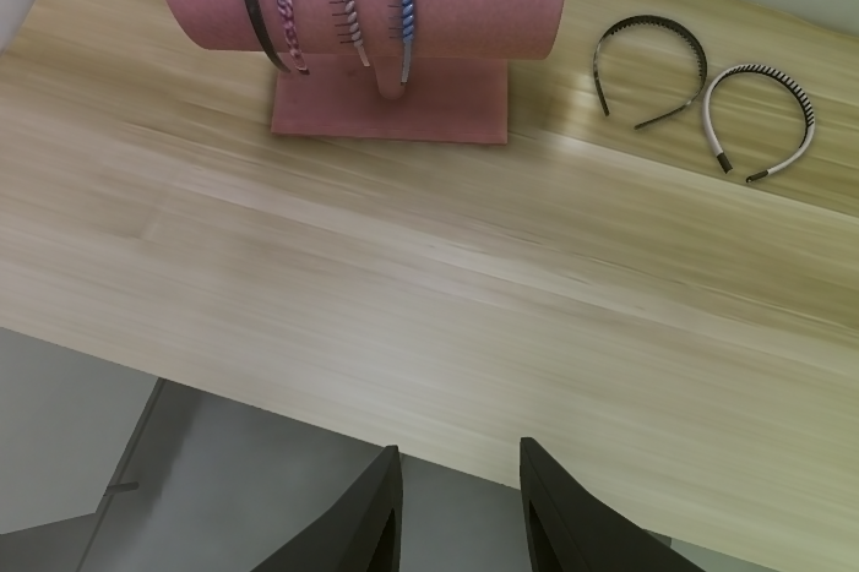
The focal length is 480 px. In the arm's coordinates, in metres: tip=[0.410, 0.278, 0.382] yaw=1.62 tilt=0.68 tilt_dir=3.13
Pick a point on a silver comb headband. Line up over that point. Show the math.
Silver comb headband: at (348, 7)
Spot straight below the gripper: (448, 439)
Offset right in the image ≈ -0.057 m
Offset up in the image ≈ 0.292 m
Image right, in the arm's axes = (cos(yaw), sin(yaw)) = (cos(1.62), sin(1.62)) = (-0.049, 0.999)
Image up, in the arm's axes = (-sin(yaw), cos(yaw)) = (-0.999, -0.049)
Move = offset right * image right + offset up * image up = -0.057 * (-0.049, 0.999) + 0.292 * (-0.999, -0.049) = (-0.289, -0.071) m
Goal = tip + move = (0.410, 0.278) + (-0.289, -0.071) = (0.121, 0.207) m
Distance to move = sqrt((-0.289)^2 + (-0.071)^2) = 0.298 m
Lined up already (within 0.02 m)? 0.298 >= 0.02, so no
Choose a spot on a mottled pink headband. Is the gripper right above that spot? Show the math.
Mottled pink headband: at (283, 0)
Spot straight below the gripper: (448, 439)
Offset right in the image ≈ -0.100 m
Offset up in the image ≈ 0.296 m
Image right, in the arm's axes = (cos(yaw), sin(yaw)) = (cos(1.62), sin(1.62)) = (-0.049, 0.999)
Image up, in the arm's axes = (-sin(yaw), cos(yaw)) = (-0.999, -0.049)
Move = offset right * image right + offset up * image up = -0.100 * (-0.049, 0.999) + 0.296 * (-0.999, -0.049) = (-0.291, -0.114) m
Goal = tip + move = (0.410, 0.278) + (-0.291, -0.114) = (0.119, 0.164) m
Distance to move = sqrt((-0.291)^2 + (-0.114)^2) = 0.313 m
Lined up (within 0.02 m)? 0.313 >= 0.02, so no
